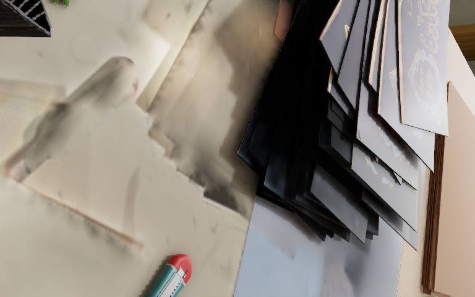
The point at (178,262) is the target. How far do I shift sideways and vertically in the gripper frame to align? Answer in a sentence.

You'd move 20 millimeters left and 93 millimeters down.

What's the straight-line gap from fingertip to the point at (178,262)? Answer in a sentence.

Distance is 387 millimeters.

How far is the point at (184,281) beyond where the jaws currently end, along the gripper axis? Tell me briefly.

Around 383 millimeters to go.

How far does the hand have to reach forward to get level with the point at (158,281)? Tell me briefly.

Still 359 millimeters.

